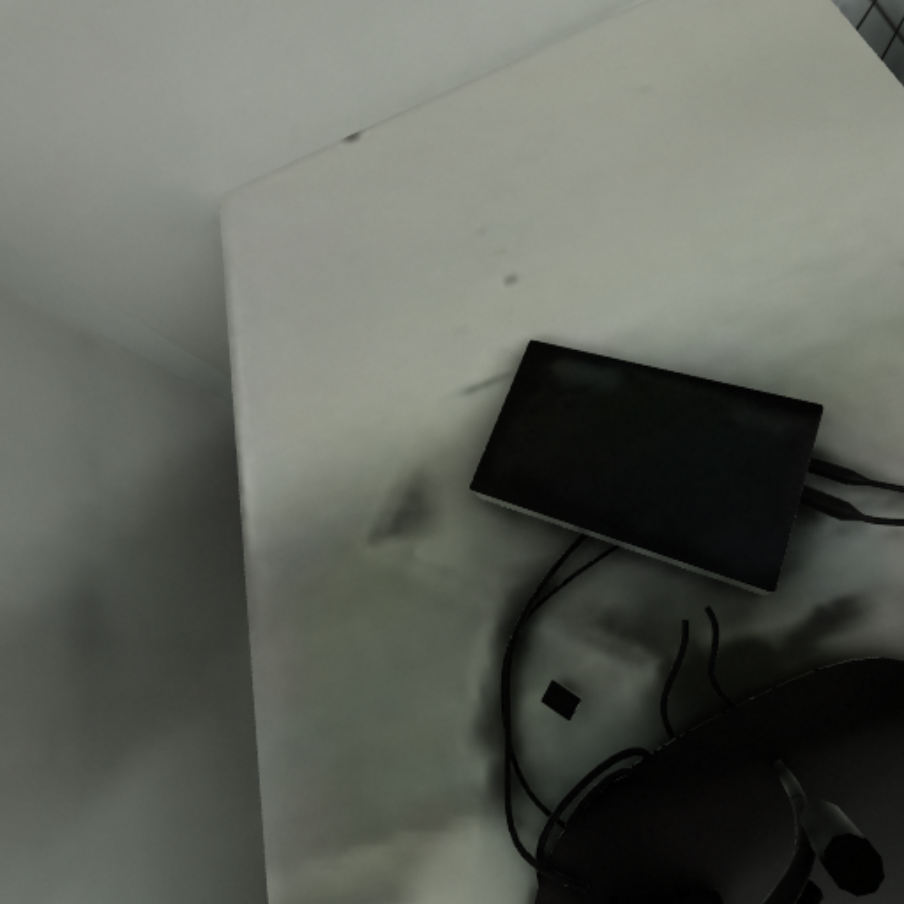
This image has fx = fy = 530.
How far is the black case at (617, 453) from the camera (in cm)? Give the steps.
Actual size ≈ 18.8 cm
Edge pixels: (496, 421), (799, 501)
Apparent size = sqrt((799 - 496)^2 + (501 - 421)^2) = 313 px
Depth = focal length * actual size / apparent size = 530 * 18.8 / 313 = 31.8 cm
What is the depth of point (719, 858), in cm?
26.3
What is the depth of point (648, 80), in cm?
45.8
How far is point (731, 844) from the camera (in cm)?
26.4
